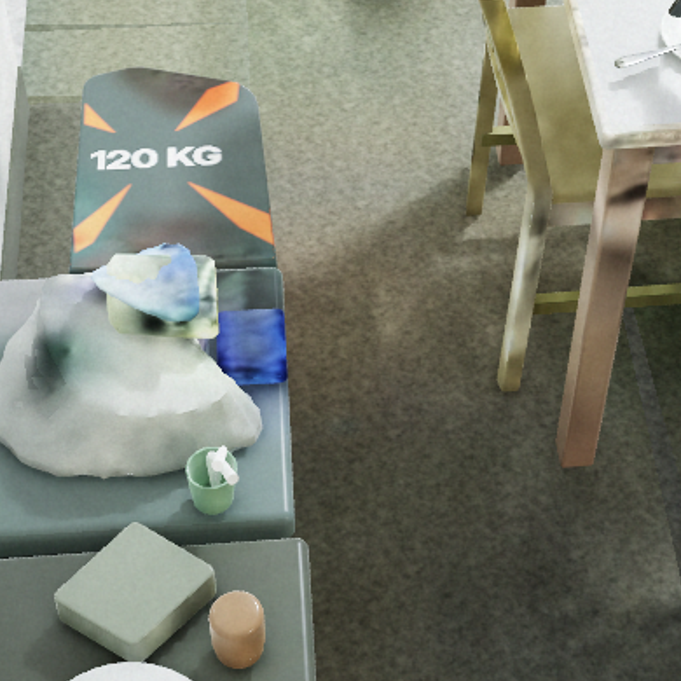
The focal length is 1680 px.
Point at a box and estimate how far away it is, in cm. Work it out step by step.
Location: (119, 619)
Edge pixels: (88, 637), (183, 550)
Span in pixels = √((183 − 88)² + (637 − 550)²) = 129 px
Real span ≈ 14.1 cm
Depth = focal length × real span ÷ span in pixels = 1680 × 14.1 ÷ 129 = 183.6 cm
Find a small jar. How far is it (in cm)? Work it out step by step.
Location: (240, 650)
Edge pixels: (211, 630), (264, 630)
Span in pixels = 264 − 211 = 53 px
Real span ≈ 5.9 cm
Depth = focal length × real span ÷ span in pixels = 1680 × 5.9 ÷ 53 = 187.0 cm
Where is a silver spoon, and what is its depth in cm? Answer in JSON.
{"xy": [629, 60], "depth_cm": 204.9}
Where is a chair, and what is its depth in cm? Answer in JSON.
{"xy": [543, 41], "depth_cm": 255.3}
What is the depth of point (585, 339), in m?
2.348
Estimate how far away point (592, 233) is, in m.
2.226
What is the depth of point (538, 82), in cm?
249.2
